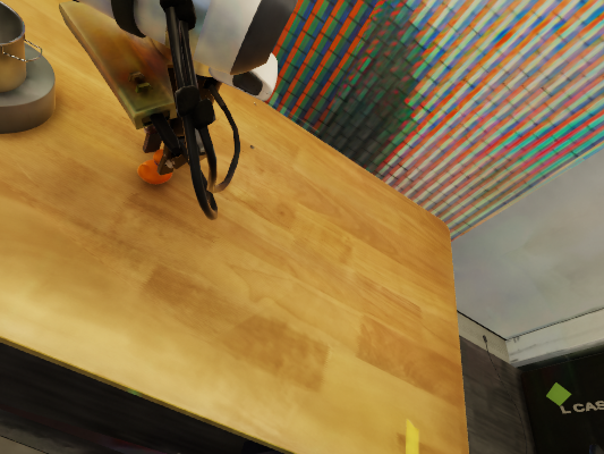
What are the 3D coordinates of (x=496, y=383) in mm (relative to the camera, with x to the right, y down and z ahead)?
(1013, 809, 1757)

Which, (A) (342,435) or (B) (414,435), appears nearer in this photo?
(A) (342,435)

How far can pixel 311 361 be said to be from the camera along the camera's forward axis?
483mm

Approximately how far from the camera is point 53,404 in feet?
2.921

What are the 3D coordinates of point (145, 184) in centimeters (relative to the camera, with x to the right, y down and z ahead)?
(-22.6, -6.1, 50.4)

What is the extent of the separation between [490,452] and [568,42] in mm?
1607

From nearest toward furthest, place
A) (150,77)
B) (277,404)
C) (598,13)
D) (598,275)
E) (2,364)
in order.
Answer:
(150,77), (277,404), (598,13), (2,364), (598,275)

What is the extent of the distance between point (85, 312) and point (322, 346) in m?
0.305

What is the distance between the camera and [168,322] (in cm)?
41.8

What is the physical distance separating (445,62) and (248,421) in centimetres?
87.0

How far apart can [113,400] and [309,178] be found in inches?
32.32

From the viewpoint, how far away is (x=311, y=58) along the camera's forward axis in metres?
0.895

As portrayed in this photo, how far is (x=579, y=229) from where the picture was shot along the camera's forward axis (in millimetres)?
1329

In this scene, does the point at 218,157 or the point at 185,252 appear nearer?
the point at 185,252

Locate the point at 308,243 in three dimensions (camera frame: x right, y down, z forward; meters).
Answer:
(0.012, 0.029, 0.601)

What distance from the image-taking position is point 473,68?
0.831 meters

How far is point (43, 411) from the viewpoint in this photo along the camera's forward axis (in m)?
0.874

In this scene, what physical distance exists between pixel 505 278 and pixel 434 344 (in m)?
1.232

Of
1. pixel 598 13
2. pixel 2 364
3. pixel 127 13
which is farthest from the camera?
pixel 2 364

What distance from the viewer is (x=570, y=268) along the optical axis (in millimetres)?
1476

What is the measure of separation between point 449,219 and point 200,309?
38.05 inches

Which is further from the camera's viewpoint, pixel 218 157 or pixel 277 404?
pixel 218 157

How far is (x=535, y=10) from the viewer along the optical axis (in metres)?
0.729
